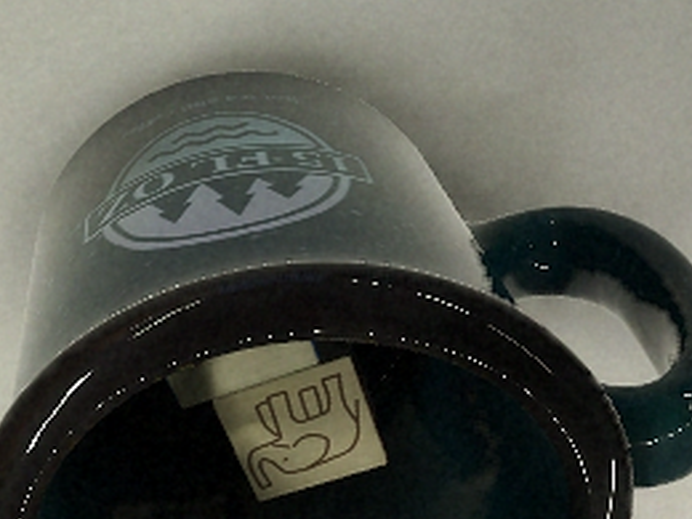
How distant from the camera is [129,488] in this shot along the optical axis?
199mm

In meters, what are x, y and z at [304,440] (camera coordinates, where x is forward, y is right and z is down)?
(0.195, -0.009, 0.037)

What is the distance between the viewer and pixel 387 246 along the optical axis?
14.1 cm

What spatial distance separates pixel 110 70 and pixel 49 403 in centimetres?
9.5

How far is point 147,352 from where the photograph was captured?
121 mm

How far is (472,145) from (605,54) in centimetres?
3.2

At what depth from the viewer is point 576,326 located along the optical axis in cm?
25.2

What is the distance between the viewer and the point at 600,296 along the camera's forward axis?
21.1 centimetres

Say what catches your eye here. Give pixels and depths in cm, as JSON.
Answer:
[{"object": "wooden block", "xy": [264, 421], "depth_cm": 19.1}]

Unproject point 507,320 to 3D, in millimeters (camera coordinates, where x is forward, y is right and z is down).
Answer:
(130, 20, 8)

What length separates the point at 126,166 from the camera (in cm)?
17.1

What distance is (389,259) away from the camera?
136mm

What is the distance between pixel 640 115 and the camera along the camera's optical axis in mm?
226
